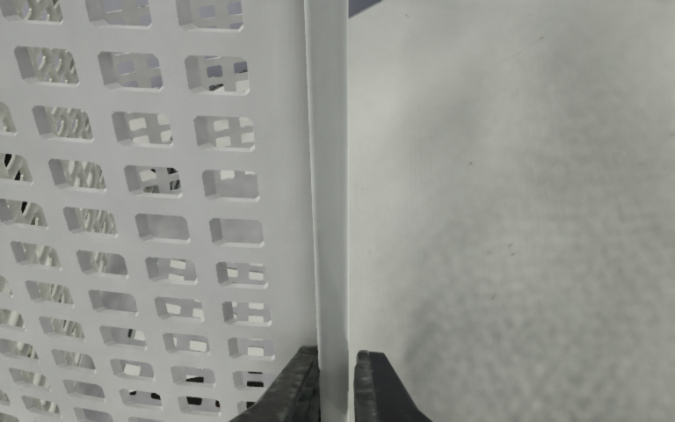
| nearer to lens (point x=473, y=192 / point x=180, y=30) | point x=180, y=30 |
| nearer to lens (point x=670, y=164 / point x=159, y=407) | point x=159, y=407 |
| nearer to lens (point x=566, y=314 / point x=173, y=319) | point x=173, y=319 |
